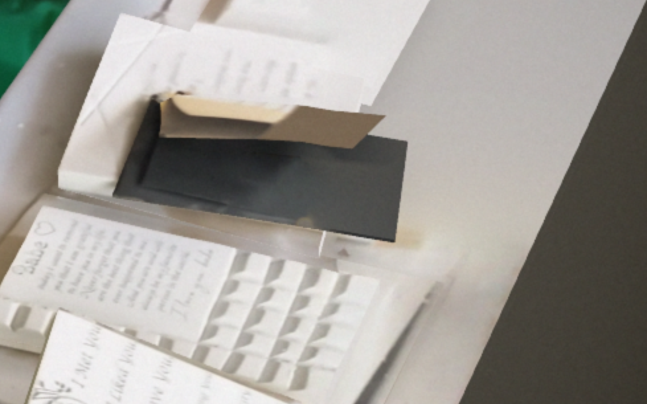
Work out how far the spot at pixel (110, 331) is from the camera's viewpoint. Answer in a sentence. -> The spot at pixel (110, 331) sits about 234cm away.
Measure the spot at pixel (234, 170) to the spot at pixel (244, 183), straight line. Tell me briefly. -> Straight line: 2cm.
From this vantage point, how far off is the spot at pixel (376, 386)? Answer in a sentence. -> That's 242cm.
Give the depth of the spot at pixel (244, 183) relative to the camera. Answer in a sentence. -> I'd estimate 256cm.
